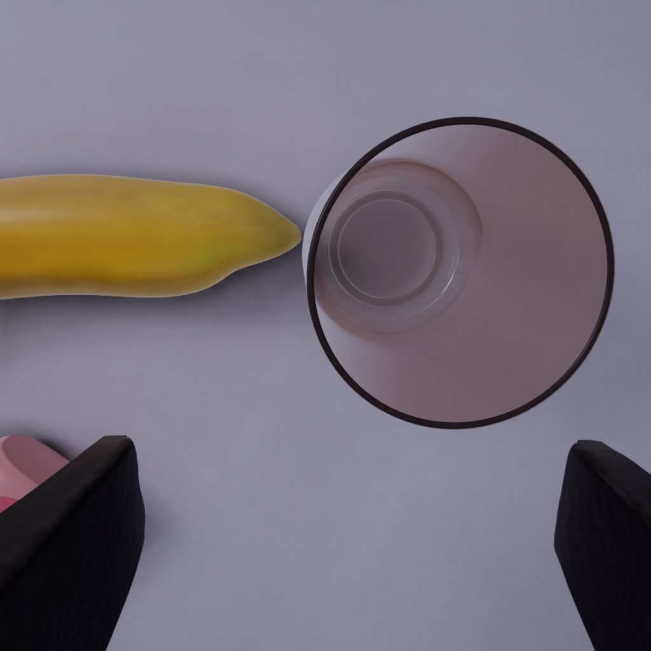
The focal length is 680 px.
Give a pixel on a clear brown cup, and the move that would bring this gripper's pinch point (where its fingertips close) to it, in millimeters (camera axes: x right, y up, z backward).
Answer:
[426, 274], offset (32, 47, -128)

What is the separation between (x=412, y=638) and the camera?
277mm

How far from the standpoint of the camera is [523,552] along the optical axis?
0.274m

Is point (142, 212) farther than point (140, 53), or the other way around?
point (140, 53)

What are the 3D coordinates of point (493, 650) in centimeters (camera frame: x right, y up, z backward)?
(6.9, -13.4, -28.0)

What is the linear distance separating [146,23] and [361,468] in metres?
0.176

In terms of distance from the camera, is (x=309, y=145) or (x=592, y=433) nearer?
(x=309, y=145)

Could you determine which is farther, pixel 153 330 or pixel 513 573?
pixel 513 573

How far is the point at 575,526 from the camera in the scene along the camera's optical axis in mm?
111

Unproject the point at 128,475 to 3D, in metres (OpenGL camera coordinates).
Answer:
(-0.033, -0.025, -0.113)

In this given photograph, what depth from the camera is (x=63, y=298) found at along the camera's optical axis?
242mm

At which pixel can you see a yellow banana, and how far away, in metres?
[79, 256], 0.200 metres

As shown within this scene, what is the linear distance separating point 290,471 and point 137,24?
16.8 cm

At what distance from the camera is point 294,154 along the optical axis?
0.240 metres

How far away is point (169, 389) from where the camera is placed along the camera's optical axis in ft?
0.823

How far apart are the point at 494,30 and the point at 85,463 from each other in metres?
0.205

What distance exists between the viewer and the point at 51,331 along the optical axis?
244 millimetres

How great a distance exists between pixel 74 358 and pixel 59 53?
4.14 inches

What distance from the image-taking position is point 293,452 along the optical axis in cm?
25.9
